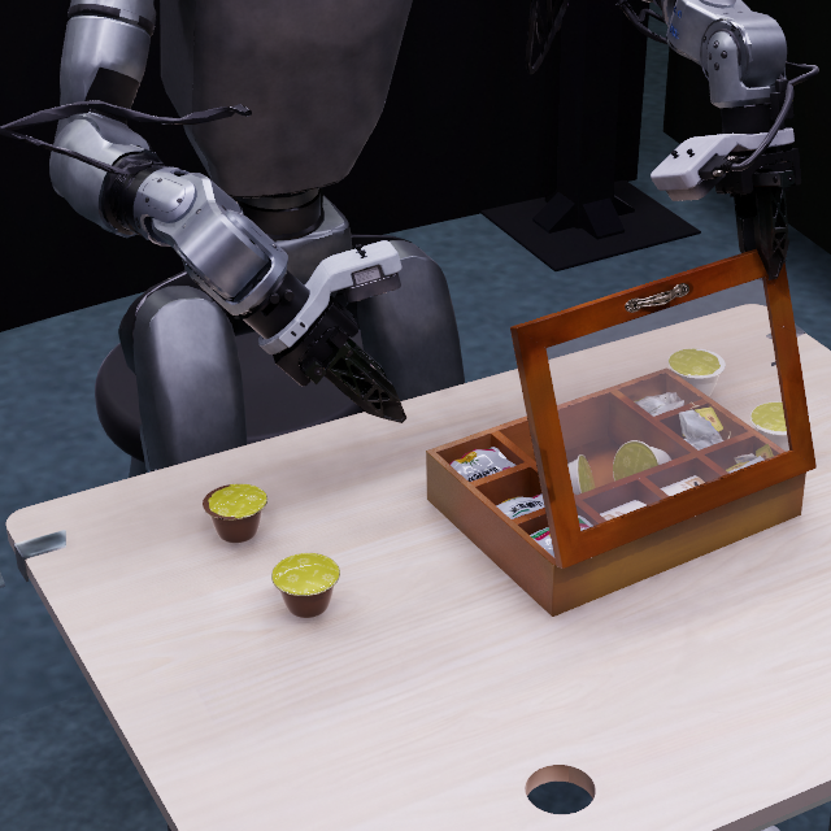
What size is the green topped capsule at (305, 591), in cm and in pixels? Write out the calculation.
True size ≈ 5.2 cm
Opposite edges: (305, 553), (305, 617)
Apparent size = 617 − 553 = 64 px
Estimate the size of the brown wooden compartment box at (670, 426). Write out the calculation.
True size ≈ 32.5 cm
Opposite edges: (432, 503), (803, 384)
Apparent size = √((803 − 432)² + (503 − 384)²) = 390 px
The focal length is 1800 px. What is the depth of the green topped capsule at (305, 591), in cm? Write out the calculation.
Depth = focal length × true size ÷ apparent size = 1800 × 5.2 ÷ 64 = 146.2 cm
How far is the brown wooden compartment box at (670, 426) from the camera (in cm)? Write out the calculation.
Depth = focal length × true size ÷ apparent size = 1800 × 32.5 ÷ 390 = 150.0 cm
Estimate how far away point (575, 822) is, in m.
1.23
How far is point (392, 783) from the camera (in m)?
1.26
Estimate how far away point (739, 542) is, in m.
1.50
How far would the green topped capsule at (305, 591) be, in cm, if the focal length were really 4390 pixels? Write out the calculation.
Depth = focal length × true size ÷ apparent size = 4390 × 5.2 ÷ 64 = 356.7 cm
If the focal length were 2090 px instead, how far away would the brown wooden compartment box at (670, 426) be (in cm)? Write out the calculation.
Depth = focal length × true size ÷ apparent size = 2090 × 32.5 ÷ 390 = 174.2 cm
